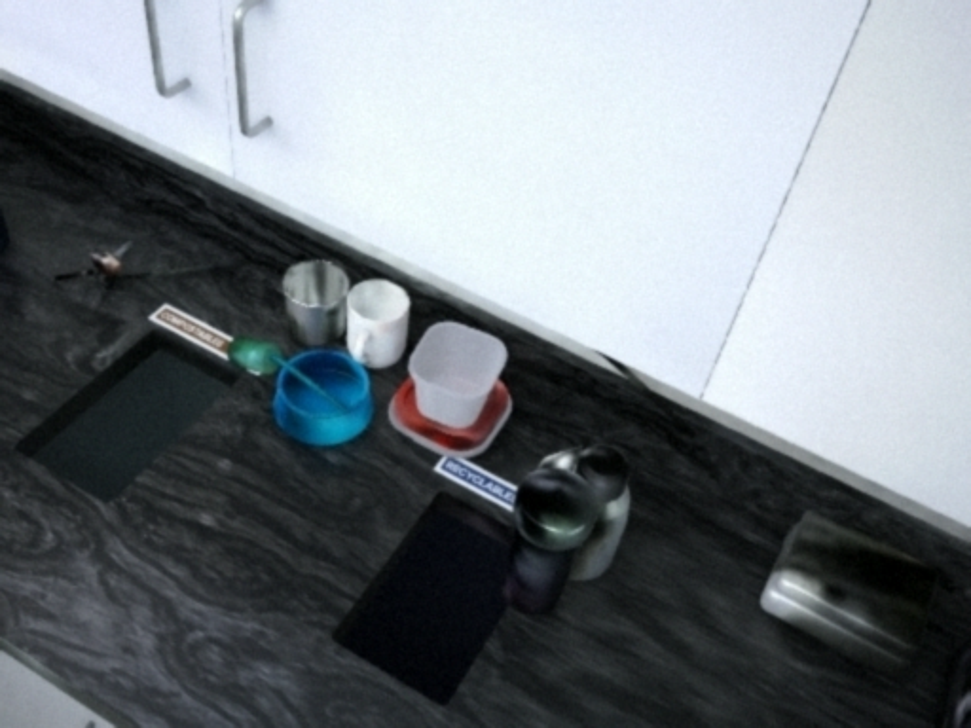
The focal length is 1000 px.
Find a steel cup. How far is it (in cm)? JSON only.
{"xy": [306, 292], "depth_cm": 136.5}
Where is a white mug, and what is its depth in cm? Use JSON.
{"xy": [376, 325], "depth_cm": 125.5}
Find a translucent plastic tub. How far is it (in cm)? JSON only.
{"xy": [473, 361], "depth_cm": 123.5}
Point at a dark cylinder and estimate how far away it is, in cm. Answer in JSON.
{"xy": [537, 554], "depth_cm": 100.8}
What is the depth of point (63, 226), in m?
1.44
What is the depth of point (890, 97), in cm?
52.4
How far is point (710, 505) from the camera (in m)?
1.24
